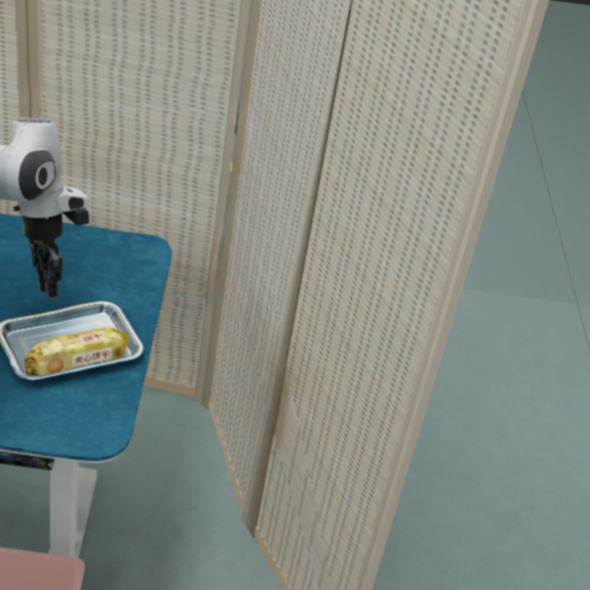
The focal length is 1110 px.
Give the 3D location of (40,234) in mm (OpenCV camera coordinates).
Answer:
(-481, -115, 2077)

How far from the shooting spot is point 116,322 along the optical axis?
2214mm

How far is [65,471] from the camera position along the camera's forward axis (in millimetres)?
2397

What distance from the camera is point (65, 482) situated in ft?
7.935

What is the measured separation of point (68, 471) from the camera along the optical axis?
239.7 cm

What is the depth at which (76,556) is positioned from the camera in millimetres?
2619

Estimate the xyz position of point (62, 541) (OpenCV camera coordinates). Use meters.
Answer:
(-0.546, 0.575, 2.537)

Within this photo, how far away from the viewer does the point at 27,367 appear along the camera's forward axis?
2043mm

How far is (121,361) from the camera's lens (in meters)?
2.101

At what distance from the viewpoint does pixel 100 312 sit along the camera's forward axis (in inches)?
87.94

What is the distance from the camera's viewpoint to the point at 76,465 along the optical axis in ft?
8.040

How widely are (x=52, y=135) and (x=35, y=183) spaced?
4.70 inches

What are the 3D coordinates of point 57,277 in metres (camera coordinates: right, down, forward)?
(-0.456, -0.034, 2.109)
